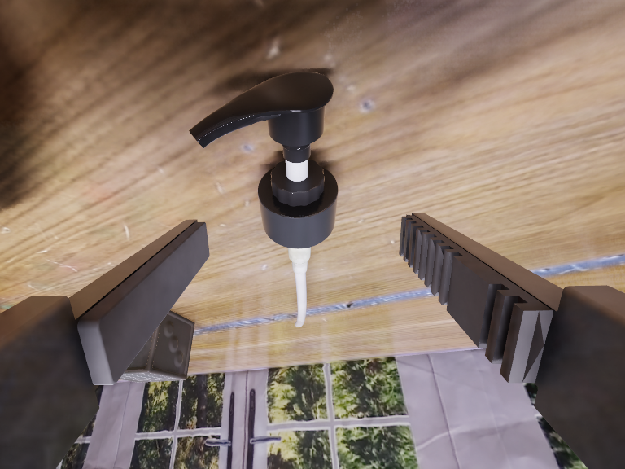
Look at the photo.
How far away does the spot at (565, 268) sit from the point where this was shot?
Around 22.9 cm
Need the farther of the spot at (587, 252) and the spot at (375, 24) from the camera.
The spot at (587, 252)
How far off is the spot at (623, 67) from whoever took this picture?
Around 10.1 cm
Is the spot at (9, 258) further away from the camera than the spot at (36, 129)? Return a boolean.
True
